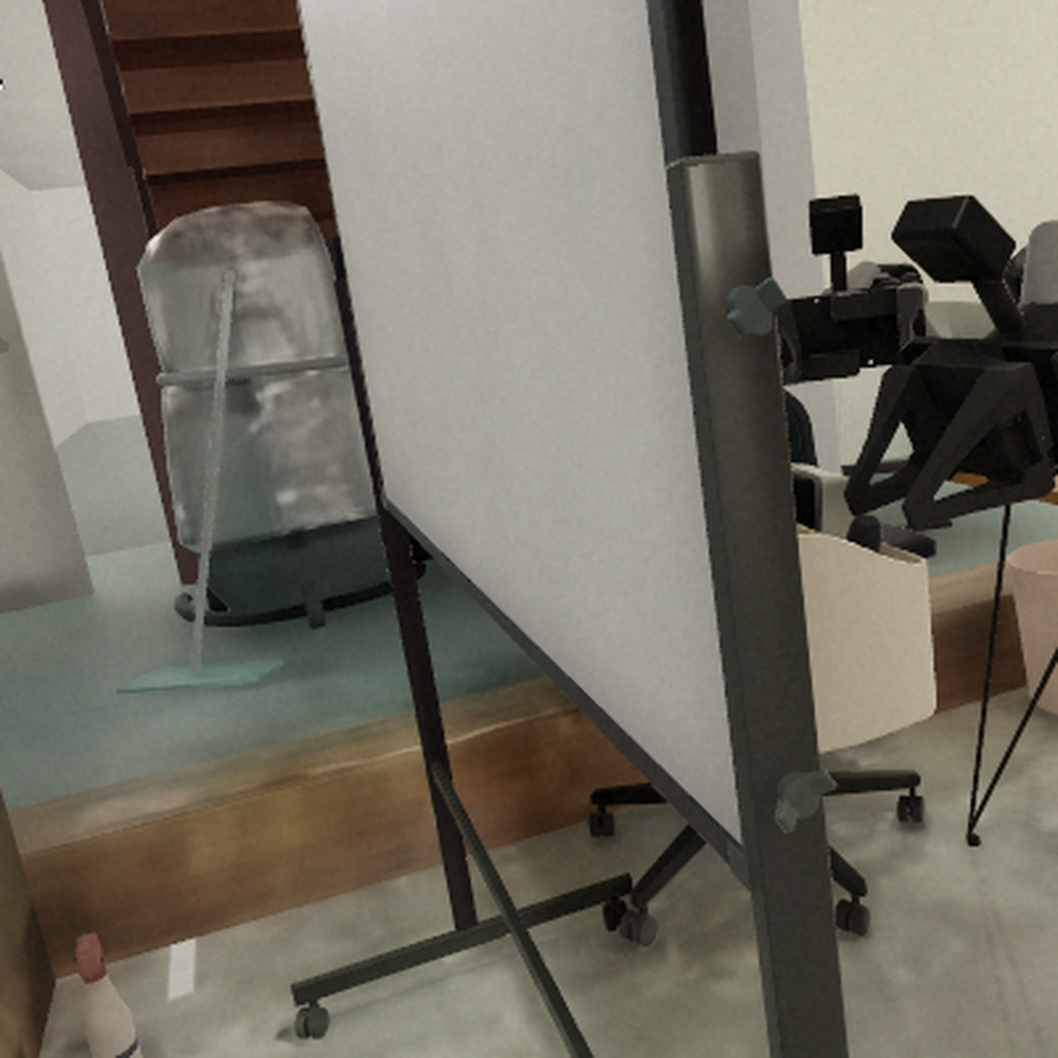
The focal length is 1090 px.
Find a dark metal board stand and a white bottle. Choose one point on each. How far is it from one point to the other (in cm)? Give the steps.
Dark metal board stand: pixel (723, 297), depth ≈ 42.5 cm
White bottle: pixel (109, 1011), depth ≈ 164.9 cm
Offset in the image plane ≈ 117.3 cm
Depth offset = 164.9 - 42.5 = 122.4 cm
Distance = √(offset in the image plane² + depth offset²) = √(117.3² + 122.4²) = 169.5 cm
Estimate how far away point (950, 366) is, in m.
0.533
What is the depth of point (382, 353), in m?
1.343
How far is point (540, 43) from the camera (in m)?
0.570
